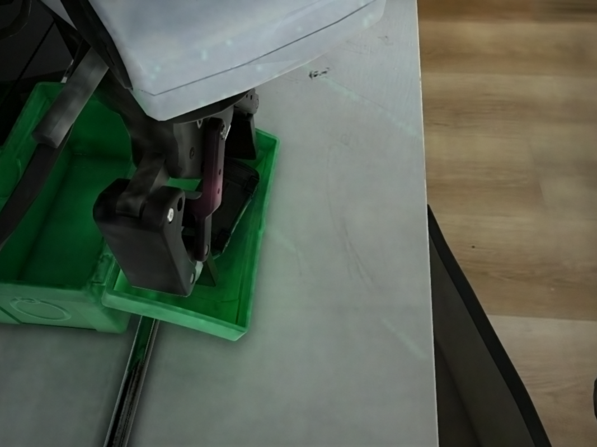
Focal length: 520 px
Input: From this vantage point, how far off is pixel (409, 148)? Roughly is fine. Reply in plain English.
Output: The depth is 0.37 meters.
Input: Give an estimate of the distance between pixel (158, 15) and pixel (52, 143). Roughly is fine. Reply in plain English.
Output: It's about 0.05 meters.
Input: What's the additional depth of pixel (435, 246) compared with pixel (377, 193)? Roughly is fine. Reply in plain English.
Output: Pixel (435, 246) sits 0.11 meters further back.
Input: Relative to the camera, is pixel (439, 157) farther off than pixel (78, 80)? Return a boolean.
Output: True
